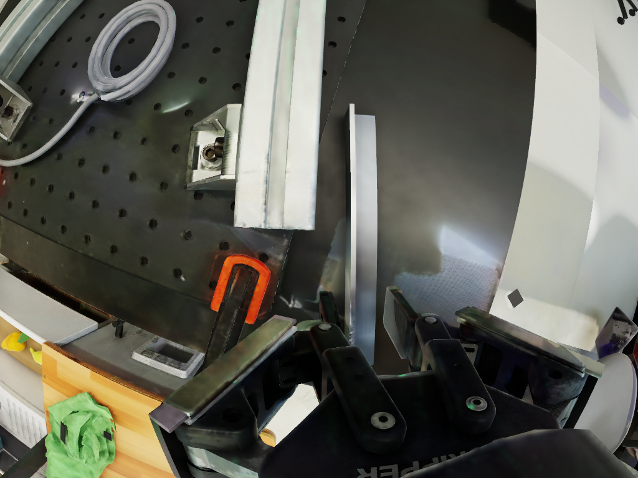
<question>Depth of the grey cable at (52, 142) from the viewer? Round it. Reply in plain English.</question>
<answer>The grey cable at (52, 142) is at a depth of 17 centimeters.</answer>
<question>Where along the depth axis is the green cloth at (86, 447), counting from the camera? Round it. Reply in plain English.</question>
<answer>The green cloth at (86, 447) has a depth from the camera of 34 centimeters.</answer>
<question>In the actual world, the green cloth at (86, 447) is how far from the grey cable at (52, 142)? Round it. Reply in plain English.</question>
<answer>The vector from the green cloth at (86, 447) to the grey cable at (52, 142) has a length of 47 centimeters.</answer>
<question>is the point at (253, 207) nearer to camera compared to the angle bar at (359, 313)
(yes/no)</question>
<answer>yes</answer>
<question>Which of these two is further from the camera: the point at (293, 239), the point at (232, 429)? Reply in plain English.</question>
<answer>Comparing the point at (232, 429) and the point at (293, 239), the more distant object is the point at (293, 239).</answer>
